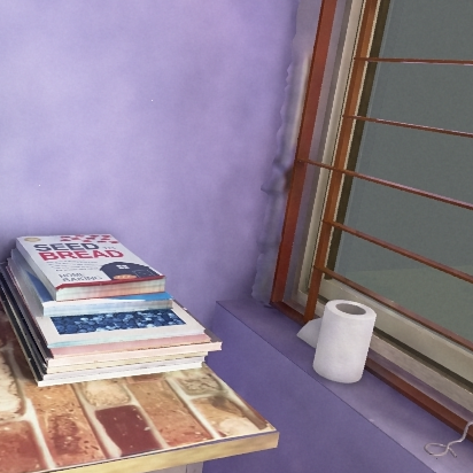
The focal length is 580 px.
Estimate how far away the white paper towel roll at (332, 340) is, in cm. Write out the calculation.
Real size ~ 11.8 cm
Opposite edges: (324, 377), (343, 299)
Size in the image = sqrt((343 - 324)**2 + (377 - 299)**2) = 80 px
Distance from the camera = focal length * real size / size in the image = 580 * 11.8 / 80 = 85.5 cm
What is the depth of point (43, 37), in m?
0.82
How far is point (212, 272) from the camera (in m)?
1.07
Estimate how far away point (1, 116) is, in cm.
83.3
